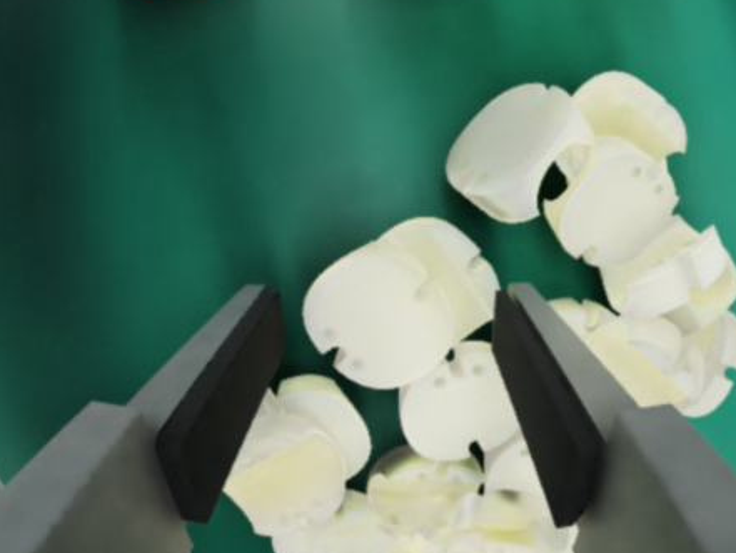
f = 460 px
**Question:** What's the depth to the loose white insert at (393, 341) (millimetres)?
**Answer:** 85 mm.

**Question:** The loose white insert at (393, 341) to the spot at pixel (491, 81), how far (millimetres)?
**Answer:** 56 mm.

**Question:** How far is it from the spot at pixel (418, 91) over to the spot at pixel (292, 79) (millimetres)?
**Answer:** 25 mm.

